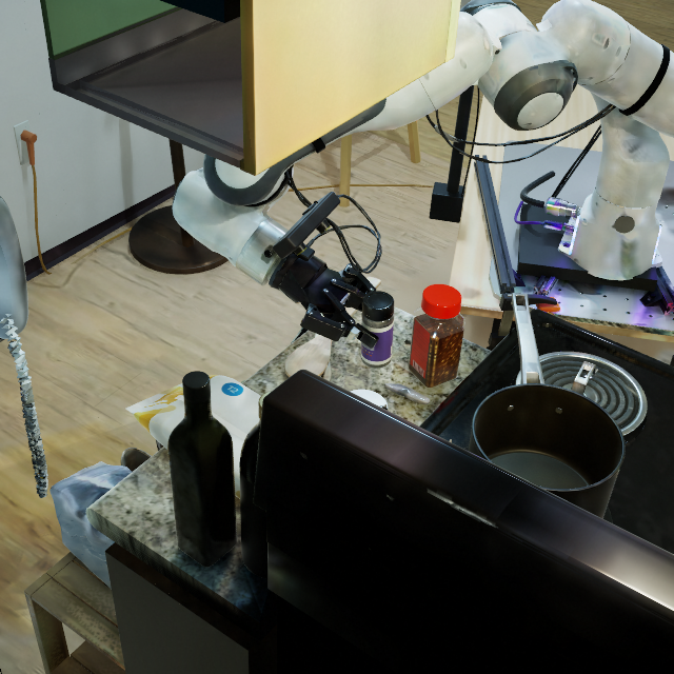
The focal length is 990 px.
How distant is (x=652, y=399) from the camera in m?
1.376

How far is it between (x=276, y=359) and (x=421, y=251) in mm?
1827

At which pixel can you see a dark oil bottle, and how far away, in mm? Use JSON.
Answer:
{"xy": [193, 499], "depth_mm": 1122}

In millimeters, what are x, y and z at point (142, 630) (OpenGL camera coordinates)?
(-257, -387, -1309)

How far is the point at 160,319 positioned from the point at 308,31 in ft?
7.346

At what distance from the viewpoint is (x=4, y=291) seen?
1.155 meters

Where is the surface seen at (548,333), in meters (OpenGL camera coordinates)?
(0.316, 0.006, -1.482)

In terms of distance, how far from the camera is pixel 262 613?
114.6 centimetres

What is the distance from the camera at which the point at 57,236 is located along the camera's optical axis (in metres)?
3.075

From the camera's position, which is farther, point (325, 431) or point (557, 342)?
point (557, 342)

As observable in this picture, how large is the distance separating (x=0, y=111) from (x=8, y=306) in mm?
1731

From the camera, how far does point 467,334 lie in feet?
9.603

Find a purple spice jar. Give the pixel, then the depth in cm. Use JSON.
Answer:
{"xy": [367, 355], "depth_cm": 142.1}

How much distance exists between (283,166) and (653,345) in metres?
1.921

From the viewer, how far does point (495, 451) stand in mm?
1260

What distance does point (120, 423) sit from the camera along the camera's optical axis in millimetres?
2582

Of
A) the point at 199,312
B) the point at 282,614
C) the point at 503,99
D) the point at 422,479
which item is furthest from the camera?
the point at 199,312

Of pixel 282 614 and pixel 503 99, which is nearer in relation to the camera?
pixel 282 614

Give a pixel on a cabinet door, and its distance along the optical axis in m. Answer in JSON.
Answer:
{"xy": [450, 51], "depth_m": 0.949}

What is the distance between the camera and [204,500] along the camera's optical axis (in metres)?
1.115

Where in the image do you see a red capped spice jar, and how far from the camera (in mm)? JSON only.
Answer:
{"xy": [437, 337], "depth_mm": 1393}
